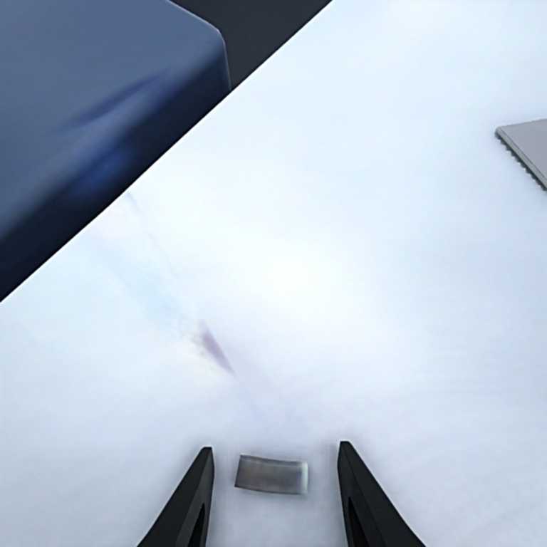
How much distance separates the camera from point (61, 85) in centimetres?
about 21.1cm
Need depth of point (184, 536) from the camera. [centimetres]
about 7.3cm
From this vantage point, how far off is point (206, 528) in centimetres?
about 9.3cm
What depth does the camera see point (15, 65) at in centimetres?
about 21.6cm
